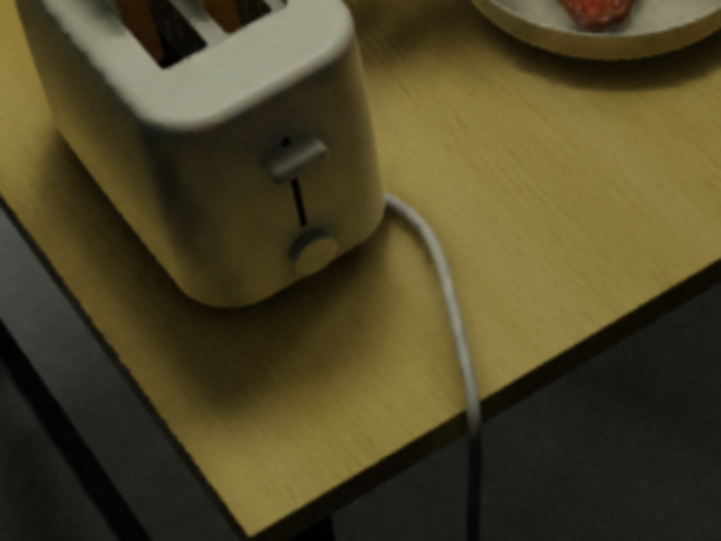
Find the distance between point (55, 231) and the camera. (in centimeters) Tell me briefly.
Along the camera's viewing axis, point (55, 231) is 119.3 cm out.
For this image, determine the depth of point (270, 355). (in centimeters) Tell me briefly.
The distance from the camera to point (270, 355) is 112.6 cm.
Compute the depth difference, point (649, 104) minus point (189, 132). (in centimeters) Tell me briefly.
From the camera, point (649, 104) is more distant than point (189, 132) by 20.3 cm.
